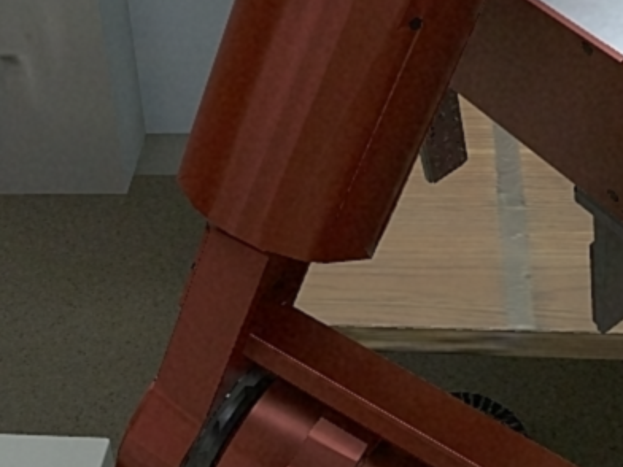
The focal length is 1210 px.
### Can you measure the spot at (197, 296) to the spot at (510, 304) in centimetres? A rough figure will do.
55

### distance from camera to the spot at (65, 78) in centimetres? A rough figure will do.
237

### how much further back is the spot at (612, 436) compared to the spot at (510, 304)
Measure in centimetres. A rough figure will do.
109

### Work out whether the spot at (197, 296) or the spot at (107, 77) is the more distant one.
spot at (107, 77)

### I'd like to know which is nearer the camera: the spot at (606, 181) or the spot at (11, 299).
spot at (606, 181)

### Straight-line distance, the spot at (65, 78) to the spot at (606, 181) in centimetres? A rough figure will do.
209

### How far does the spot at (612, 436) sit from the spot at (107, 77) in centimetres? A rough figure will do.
114

